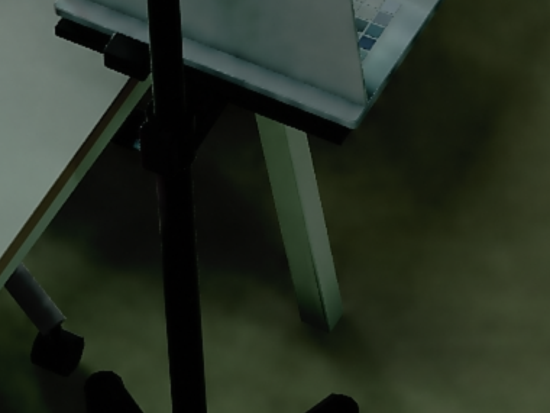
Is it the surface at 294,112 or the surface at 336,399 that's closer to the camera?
The surface at 294,112.
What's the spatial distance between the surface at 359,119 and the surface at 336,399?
0.80 m.
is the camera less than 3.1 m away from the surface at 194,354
No.
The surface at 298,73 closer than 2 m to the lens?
No.
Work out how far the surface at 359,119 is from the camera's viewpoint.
4.37 m.
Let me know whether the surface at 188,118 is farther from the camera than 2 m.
Yes.
